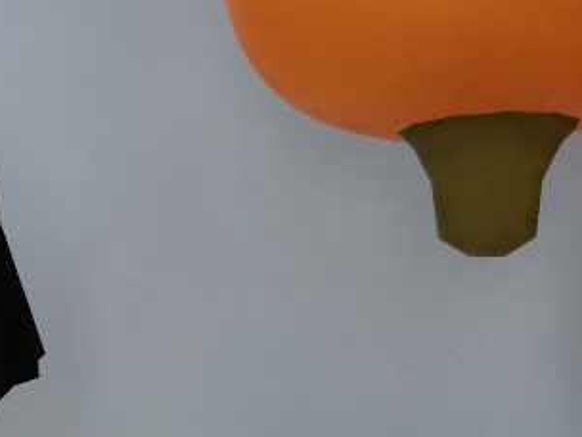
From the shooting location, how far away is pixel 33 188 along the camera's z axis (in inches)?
3.63

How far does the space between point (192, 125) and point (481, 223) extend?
2.00 inches

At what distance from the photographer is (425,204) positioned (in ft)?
0.29

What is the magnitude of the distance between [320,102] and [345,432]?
54 mm

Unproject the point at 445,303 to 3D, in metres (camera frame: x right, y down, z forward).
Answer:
(0.022, 0.012, 0.088)

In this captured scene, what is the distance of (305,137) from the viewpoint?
89mm

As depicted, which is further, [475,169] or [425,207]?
[425,207]

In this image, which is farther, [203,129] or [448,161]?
[203,129]

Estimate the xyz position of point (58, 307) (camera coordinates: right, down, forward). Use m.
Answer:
(-0.033, 0.013, 0.092)

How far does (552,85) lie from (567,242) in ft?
0.16

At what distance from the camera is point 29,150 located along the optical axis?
0.09 metres

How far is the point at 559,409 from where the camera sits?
3.41 inches

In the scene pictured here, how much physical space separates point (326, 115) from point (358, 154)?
33 millimetres

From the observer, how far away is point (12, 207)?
0.09 m

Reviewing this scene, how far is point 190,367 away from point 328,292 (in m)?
0.02

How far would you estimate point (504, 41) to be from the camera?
0.130ft

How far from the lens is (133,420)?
0.09 metres

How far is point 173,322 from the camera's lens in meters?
0.09

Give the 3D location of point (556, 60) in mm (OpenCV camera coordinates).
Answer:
(18, -11, 41)

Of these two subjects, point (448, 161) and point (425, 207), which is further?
point (425, 207)
